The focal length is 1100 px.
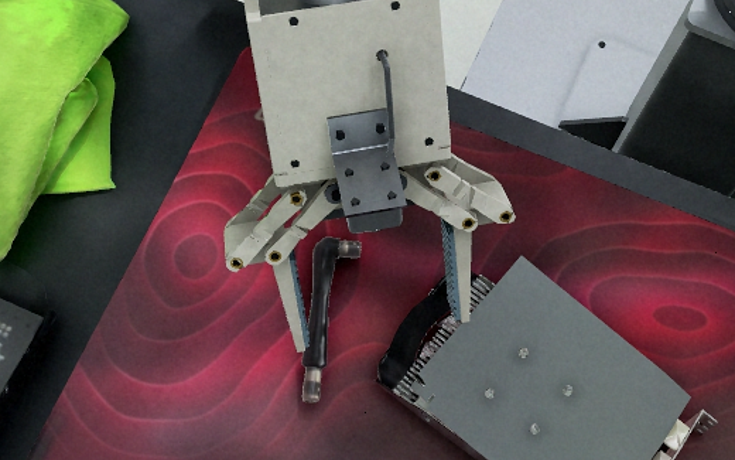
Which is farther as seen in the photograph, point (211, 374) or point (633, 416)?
point (211, 374)

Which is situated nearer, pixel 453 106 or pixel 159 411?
pixel 159 411

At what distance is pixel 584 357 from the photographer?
0.671 m

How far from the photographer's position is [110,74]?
767 millimetres

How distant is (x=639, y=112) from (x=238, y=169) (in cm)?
46.1

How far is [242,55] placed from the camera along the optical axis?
771mm

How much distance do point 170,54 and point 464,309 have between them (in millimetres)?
331

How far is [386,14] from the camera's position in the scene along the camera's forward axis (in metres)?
0.458

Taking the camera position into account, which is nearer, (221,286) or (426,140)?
(426,140)

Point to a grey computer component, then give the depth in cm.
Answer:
(566, 348), 67.2 cm

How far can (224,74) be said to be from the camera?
0.770 m

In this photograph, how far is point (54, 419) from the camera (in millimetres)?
693

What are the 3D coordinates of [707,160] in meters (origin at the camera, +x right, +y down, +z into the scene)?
(0.325, -0.066, 1.043)

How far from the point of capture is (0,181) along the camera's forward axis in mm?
704

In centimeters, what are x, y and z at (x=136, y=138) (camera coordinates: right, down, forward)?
(-15.9, -6.3, 75.5)

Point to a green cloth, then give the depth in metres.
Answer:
[27, 106], 0.711 metres

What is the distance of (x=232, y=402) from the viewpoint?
69.7 cm

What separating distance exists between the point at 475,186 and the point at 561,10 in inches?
32.22

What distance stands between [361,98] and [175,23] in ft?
1.134
